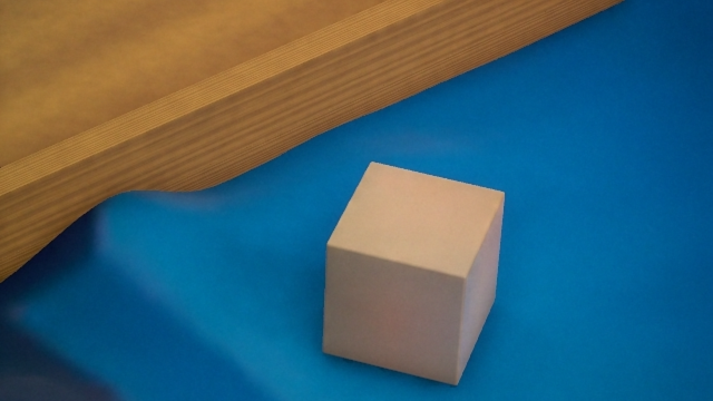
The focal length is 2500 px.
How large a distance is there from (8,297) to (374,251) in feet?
0.277

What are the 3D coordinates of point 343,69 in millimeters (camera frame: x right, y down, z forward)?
(-3, -30, 579)

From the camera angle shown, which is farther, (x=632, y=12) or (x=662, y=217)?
(x=632, y=12)

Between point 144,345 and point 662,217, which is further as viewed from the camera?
point 662,217

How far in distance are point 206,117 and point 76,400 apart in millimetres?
78

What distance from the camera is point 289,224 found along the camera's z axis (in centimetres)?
55.8

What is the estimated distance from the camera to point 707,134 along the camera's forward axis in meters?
0.596

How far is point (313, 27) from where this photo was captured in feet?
2.001

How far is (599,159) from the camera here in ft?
1.923

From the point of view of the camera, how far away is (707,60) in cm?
62.0

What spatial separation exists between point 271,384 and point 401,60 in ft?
0.353

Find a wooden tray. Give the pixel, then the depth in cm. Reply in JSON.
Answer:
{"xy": [302, 87], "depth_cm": 57.3}

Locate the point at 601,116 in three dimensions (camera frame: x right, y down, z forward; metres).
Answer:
(0.059, -0.020, 0.600)

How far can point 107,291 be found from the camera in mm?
535

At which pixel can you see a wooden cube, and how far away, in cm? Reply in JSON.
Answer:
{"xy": [435, 246], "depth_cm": 51.0}

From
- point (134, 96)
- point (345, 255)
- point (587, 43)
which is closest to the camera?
point (345, 255)

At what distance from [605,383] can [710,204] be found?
0.069m

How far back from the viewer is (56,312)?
53.4 centimetres

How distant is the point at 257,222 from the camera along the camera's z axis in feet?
1.827
